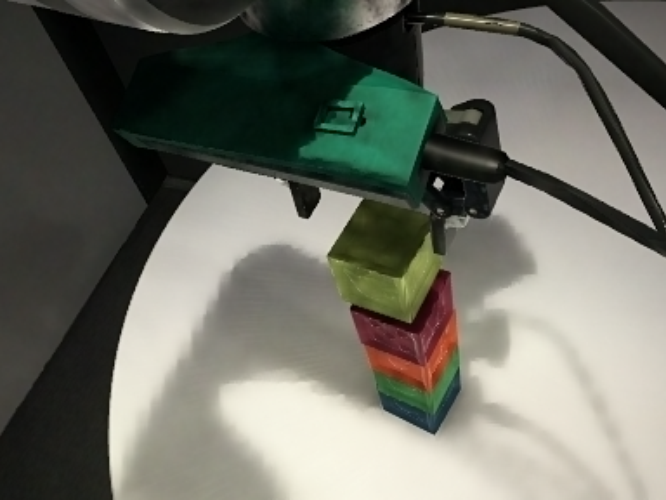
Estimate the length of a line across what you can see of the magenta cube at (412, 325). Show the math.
Physical size ≈ 7.2 cm
Edges: (365, 345), (454, 309)
Apparent size = √((454 - 365)² + (345 - 309)²) = 96 px
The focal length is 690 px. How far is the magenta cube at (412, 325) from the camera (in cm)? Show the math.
Depth = focal length × physical size / apparent size = 690 × 7.2 / 96 = 51.8 cm
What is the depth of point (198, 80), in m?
0.281
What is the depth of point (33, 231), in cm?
161.1
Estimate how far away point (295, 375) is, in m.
0.710
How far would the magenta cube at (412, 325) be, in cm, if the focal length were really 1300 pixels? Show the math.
Depth = focal length × physical size / apparent size = 1300 × 7.2 / 96 = 97.5 cm
